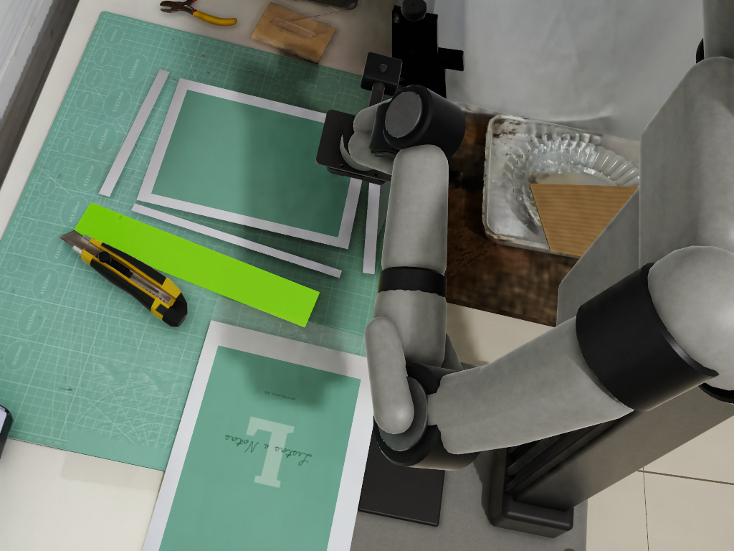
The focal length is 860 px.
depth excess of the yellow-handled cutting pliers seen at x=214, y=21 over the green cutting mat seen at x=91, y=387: 257 mm.
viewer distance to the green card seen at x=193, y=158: 1100 mm.
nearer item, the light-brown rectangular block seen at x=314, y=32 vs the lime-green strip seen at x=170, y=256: The lime-green strip.
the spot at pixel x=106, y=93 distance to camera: 1126 mm.
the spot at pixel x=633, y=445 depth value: 1157 mm.
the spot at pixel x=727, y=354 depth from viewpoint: 546 mm.
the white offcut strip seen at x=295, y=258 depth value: 1059 mm.
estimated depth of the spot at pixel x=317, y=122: 1160 mm.
